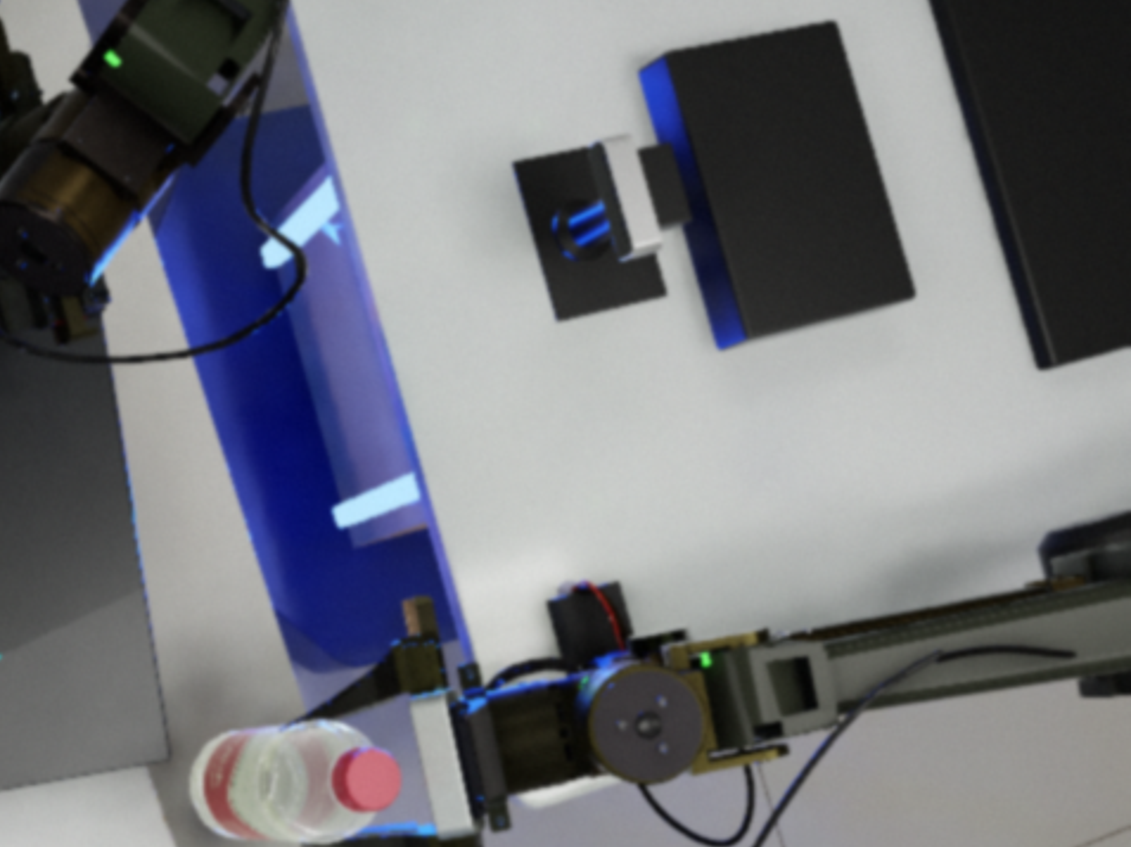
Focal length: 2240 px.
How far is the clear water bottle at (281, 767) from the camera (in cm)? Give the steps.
True size: about 6.0 cm
Endpoints: (280, 726), (284, 839)
Size in pixels = sqrt((284 - 280)^2 + (839 - 726)^2) = 113 px
Depth = focal length * true size / size in pixels = 2240 * 6.0 / 113 = 118.9 cm
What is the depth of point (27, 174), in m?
1.015
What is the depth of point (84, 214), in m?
1.008
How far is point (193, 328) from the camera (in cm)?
201.5
